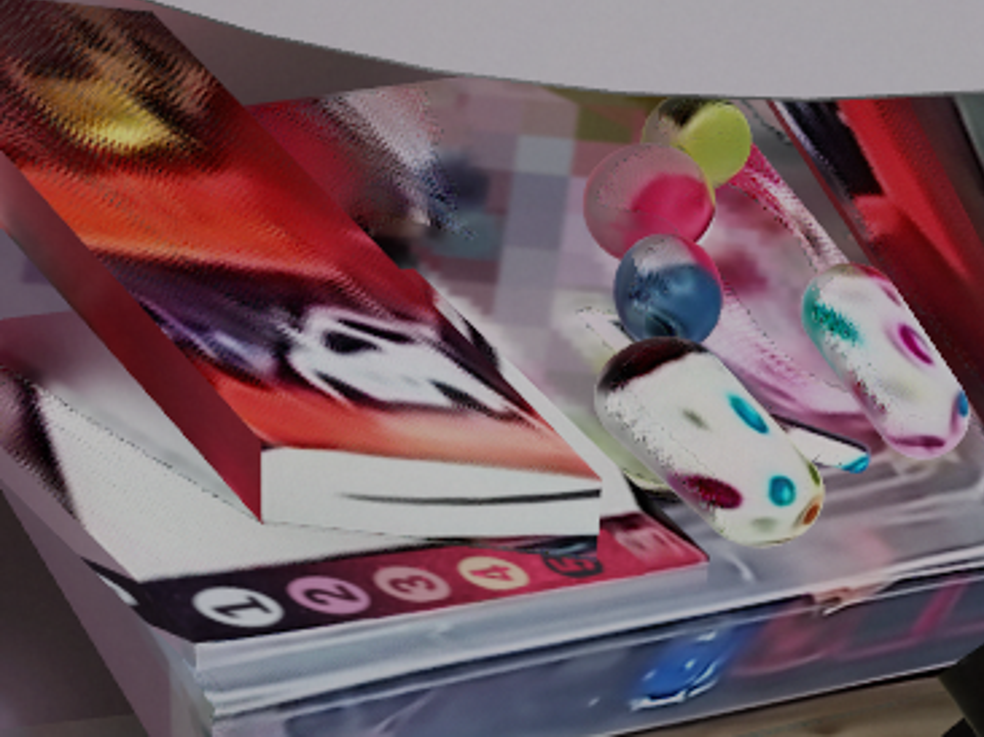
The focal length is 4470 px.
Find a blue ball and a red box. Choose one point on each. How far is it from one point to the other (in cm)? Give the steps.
Blue ball: pixel (678, 291), depth ~ 185.1 cm
Red box: pixel (192, 291), depth ~ 180.0 cm
Difference across the image ~ 19.6 cm
Depth difference = 185.1 - 180.0 = 5.1 cm
Total distance = sqrt(difference across the image**2 + depth difference**2) = sqrt(19.6**2 + 5.1**2) = 20.3 cm
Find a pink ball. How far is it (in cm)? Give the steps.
Position in the image: (662, 173)
Edge pixels: (583, 210), (712, 185)
Apparent size = sqrt((712 - 583)**2 + (210 - 185)**2) = 131 px
True size ~ 5.6 cm
Depth = focal length * true size / apparent size = 4470 * 5.6 / 131 = 191.1 cm
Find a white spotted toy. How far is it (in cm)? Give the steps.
Position in the image: (867, 305)
Edge pixels: (845, 387), (925, 333)
Apparent size = sqrt((925 - 845)**2 + (387 - 333)**2) = 97 px
True size ~ 4.0 cm
Depth = focal length * true size / apparent size = 4470 * 4.0 / 97 = 184.3 cm
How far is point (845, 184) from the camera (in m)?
2.095
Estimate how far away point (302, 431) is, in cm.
174.3
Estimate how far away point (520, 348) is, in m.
1.881
